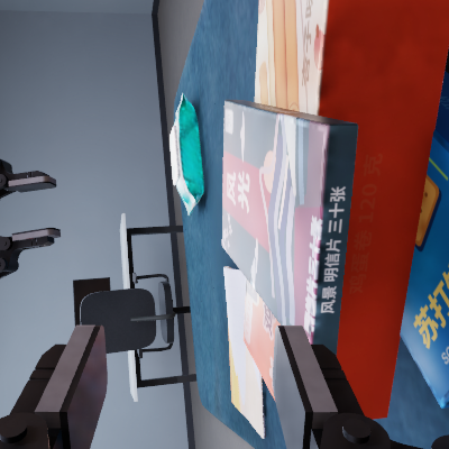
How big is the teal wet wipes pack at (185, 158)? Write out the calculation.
Physical span ≈ 21.1 cm
Endpoints: (180, 103), (191, 215)
Span in the image = √((191 - 180)² + (215 - 103)²) = 113 px
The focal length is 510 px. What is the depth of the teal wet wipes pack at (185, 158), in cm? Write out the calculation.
Distance = focal length × physical span / span in the image = 510 × 21.1 / 113 = 95.2 cm
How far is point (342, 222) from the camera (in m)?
0.189
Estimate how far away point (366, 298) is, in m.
0.249
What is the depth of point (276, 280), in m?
0.238
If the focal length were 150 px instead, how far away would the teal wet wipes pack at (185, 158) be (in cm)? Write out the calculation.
Distance = focal length × physical span / span in the image = 150 × 21.1 / 113 = 28.0 cm
